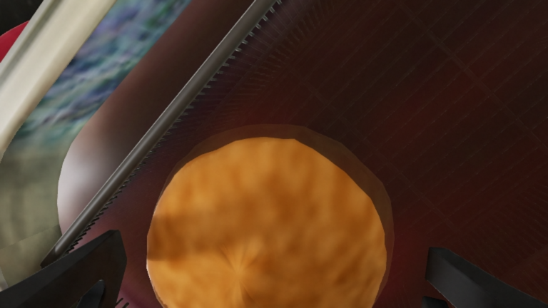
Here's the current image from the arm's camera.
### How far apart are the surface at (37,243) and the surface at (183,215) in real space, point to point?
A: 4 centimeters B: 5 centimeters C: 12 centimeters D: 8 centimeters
B: 5 centimeters

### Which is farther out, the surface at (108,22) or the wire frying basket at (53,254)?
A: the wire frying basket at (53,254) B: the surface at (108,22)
A: the wire frying basket at (53,254)

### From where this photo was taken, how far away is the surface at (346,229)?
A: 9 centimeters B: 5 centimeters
A: 9 centimeters

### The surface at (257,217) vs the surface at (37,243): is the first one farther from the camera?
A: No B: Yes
A: No

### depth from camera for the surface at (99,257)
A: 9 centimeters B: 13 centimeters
A: 9 centimeters

